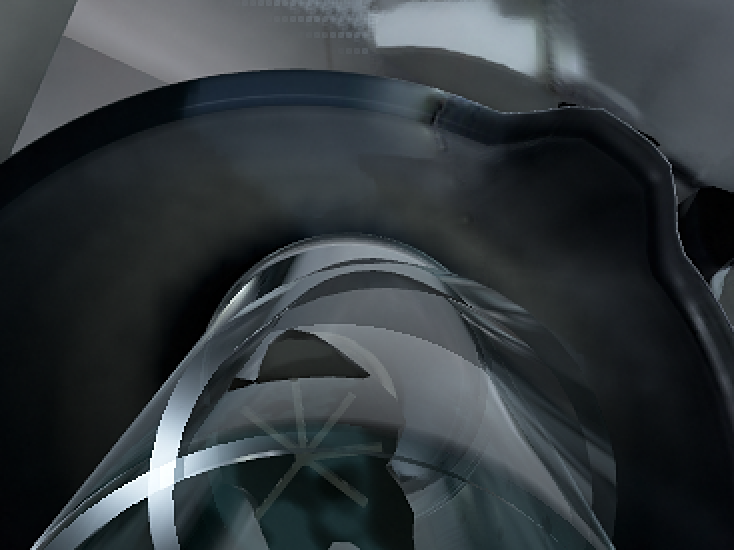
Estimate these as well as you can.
1. The surface at column 725, row 261 vs the surface at column 121, row 107: is the first one nearer the camera?
nope
2. I'd like the distance from the camera to the surface at column 677, row 295. Measure in mm. Leave out the unit.
179
3. Which object lies further away from the lens, the surface at column 683, row 303 or the surface at column 395, row 151?
surface at column 395, row 151
